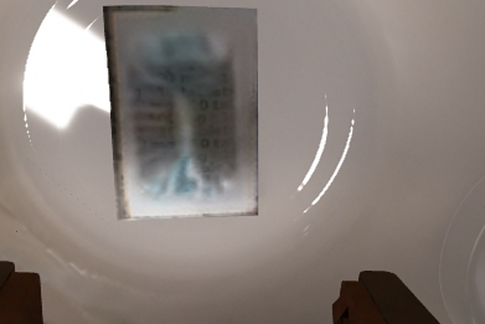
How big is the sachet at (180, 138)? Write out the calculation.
Real size: about 4.9 cm
Opposite edges: (180, 6), (180, 218)
Apparent size = 218 - 6 = 212 px
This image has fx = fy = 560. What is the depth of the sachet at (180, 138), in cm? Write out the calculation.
Distance = focal length * real size / apparent size = 560 * 4.9 / 212 = 12.9 cm
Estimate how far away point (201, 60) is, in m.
0.125
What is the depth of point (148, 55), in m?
0.125
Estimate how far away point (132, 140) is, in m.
0.133
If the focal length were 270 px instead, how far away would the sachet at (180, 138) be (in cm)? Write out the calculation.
Distance = focal length * real size / apparent size = 270 * 4.9 / 212 = 6.2 cm
